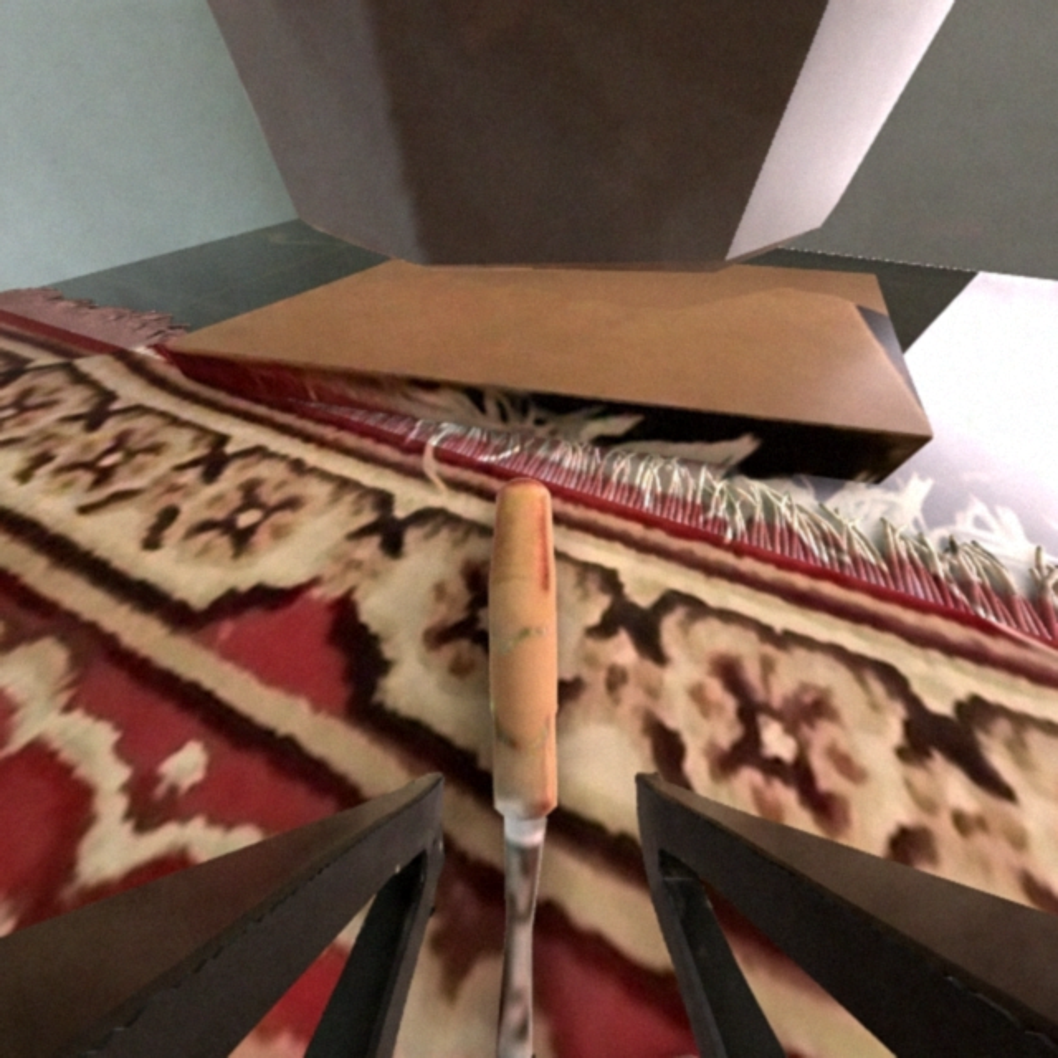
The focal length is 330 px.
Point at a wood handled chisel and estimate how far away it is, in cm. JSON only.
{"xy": [531, 754], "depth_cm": 9.1}
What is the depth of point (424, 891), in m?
0.058
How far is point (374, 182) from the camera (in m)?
0.016
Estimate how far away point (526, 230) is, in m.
0.017
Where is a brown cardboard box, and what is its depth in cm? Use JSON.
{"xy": [825, 367], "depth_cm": 20.4}
